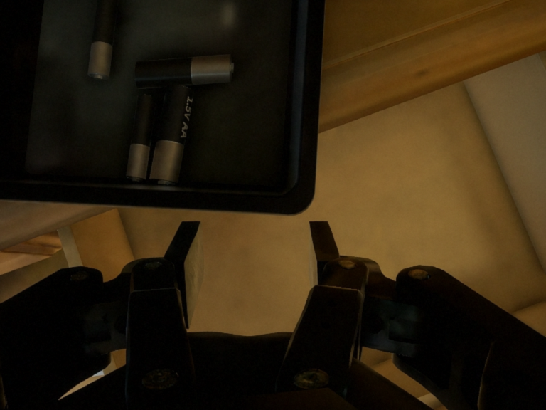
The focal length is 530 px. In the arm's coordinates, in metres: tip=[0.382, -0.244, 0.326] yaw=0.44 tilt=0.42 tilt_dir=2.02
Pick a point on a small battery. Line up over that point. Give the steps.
Small battery: pixel (97, 65)
Where the gripper would land: (266, 257)
Offset right in the picture: about -0.084 m
Offset up in the picture: about 0.095 m
Picture right, in the arm's axes = (cos(yaw), sin(yaw)) = (cos(0.44), sin(0.44)) = (0.905, 0.426)
Picture up, in the arm's axes = (-sin(yaw), cos(yaw)) = (-0.426, 0.905)
Move = offset right * picture right + offset up * picture up = -0.084 * (0.905, 0.426) + 0.095 * (-0.426, 0.905) = (-0.116, 0.050) m
Target = tip + move = (0.382, -0.244) + (-0.116, 0.050) = (0.266, -0.194) m
Distance to move = sqrt((-0.116)^2 + 0.050^2) = 0.126 m
Already lined up (within 0.02 m)? 0.126 >= 0.02, so no
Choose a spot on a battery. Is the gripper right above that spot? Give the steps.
Battery: pixel (170, 129)
Where the gripper would land: (266, 257)
Offset right in the picture: about -0.044 m
Offset up in the picture: about 0.061 m
Picture right, in the arm's axes = (cos(yaw), sin(yaw)) = (cos(0.44), sin(0.44)) = (0.905, 0.426)
Picture up, in the arm's axes = (-sin(yaw), cos(yaw)) = (-0.426, 0.905)
Move = offset right * picture right + offset up * picture up = -0.044 * (0.905, 0.426) + 0.061 * (-0.426, 0.905) = (-0.066, 0.036) m
Target = tip + move = (0.382, -0.244) + (-0.066, 0.036) = (0.316, -0.208) m
Distance to move = sqrt((-0.066)^2 + 0.036^2) = 0.075 m
Lined up (within 0.02 m)? 0.075 >= 0.02, so no
